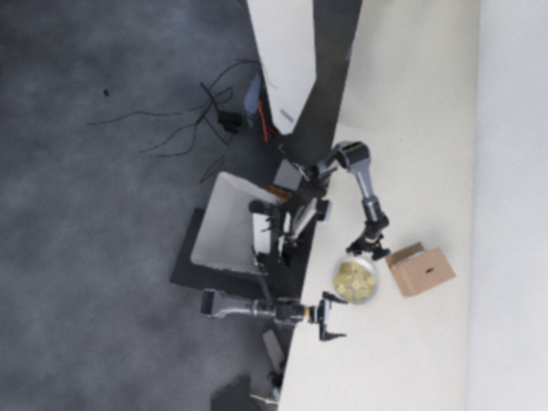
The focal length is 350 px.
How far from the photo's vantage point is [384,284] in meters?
1.483

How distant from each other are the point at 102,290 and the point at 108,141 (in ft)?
3.287

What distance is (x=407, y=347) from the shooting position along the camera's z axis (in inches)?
55.45

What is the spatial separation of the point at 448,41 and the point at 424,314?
150.6 centimetres

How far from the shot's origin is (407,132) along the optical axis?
1.744 meters

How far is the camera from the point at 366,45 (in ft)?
6.246

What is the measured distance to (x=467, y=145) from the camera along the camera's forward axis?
1.755 meters

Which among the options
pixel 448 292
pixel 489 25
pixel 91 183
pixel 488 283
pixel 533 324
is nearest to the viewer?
pixel 533 324

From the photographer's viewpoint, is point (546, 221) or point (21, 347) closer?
point (546, 221)

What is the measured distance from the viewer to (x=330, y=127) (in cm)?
259.2

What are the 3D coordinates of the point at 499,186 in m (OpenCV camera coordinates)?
(0.954, -0.079, 1.487)

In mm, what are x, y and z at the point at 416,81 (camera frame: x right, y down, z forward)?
(753, -656, 1856)

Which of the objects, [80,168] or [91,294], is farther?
[80,168]

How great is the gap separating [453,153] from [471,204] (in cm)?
26.9

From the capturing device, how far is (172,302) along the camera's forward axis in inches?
81.93

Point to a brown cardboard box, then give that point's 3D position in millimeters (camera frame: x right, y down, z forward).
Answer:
(411, 281), at (544, 302, 1391)

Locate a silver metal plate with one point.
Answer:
(367, 267)

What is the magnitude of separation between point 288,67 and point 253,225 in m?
1.203

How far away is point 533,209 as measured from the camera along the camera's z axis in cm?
127.0
